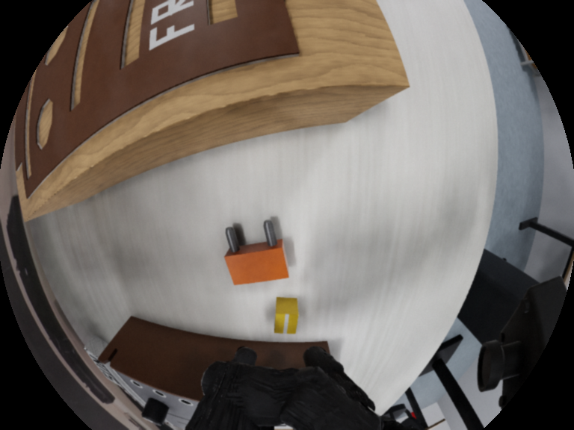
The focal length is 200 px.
- distance the wooden box at (x=359, y=48) to the brown panel at (x=255, y=34): 3 cm.
- point-to-point distance the yellow cap at (x=291, y=315)–the orange connector at (x=271, y=258): 5 cm.
- proximity winner the yellow cap at (x=291, y=315) vs the wooden box at (x=359, y=48): The wooden box.
- closer to camera (the brown panel at (x=255, y=34) vs the orange connector at (x=271, y=258)): The brown panel.
- nearer to lens (the point at (x=155, y=375) / the point at (x=237, y=421)): The point at (x=237, y=421).
- the point at (x=477, y=329) camera depth: 20 cm.
